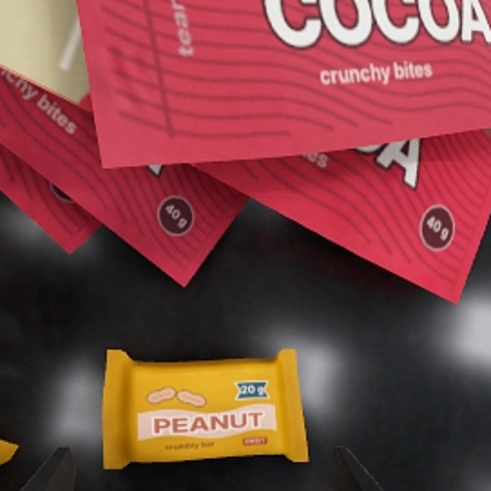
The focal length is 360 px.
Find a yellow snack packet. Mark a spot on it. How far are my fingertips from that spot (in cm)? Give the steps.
Where the fingertips would meet: at (202, 459), depth ≈ 10.8 cm
Yellow snack packet: at (154, 415), depth ≈ 12.8 cm
Forward = object depth − fingertip depth = 12.8 − 10.8 = 2.0 cm
Right of the fingertips ≈ -1.7 cm
Down from the fingertips ≈ -0.5 cm
Straight-line distance = √(forward² + right² + down²) = √(2.0² + (-1.7)² + (-0.5)²) = 2.7 cm
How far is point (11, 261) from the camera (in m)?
0.144
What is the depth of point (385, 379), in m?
0.142
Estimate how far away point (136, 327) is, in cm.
14.3
